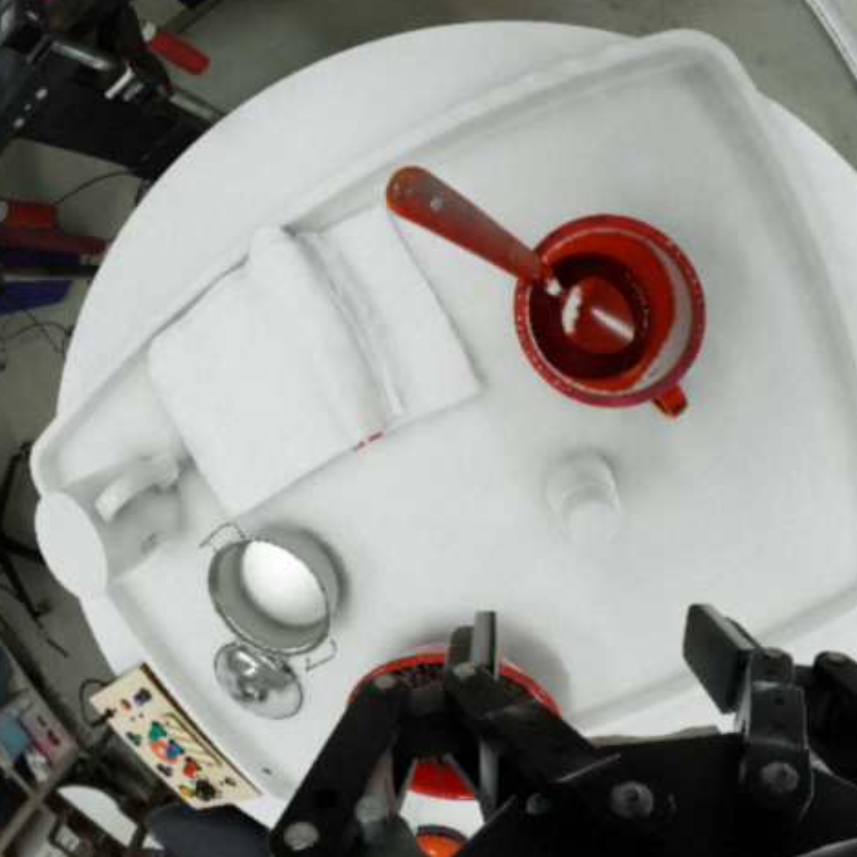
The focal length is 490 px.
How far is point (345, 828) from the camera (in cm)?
6.4
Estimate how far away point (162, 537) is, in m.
0.327
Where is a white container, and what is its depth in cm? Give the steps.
Location: (594, 488)
Endpoints: (553, 510), (615, 489)
Apparent size = sqrt((615 - 553)^2 + (510 - 489)^2) = 65 px
Physical size: about 3.6 cm
Depth = focal length * physical size / apparent size = 490 * 3.6 / 65 = 27.1 cm
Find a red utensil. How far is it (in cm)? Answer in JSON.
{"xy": [411, 196], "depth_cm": 13.5}
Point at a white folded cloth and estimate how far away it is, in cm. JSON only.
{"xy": [277, 418], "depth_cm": 30.1}
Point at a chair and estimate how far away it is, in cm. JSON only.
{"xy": [94, 791], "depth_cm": 115.0}
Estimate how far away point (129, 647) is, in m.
0.421
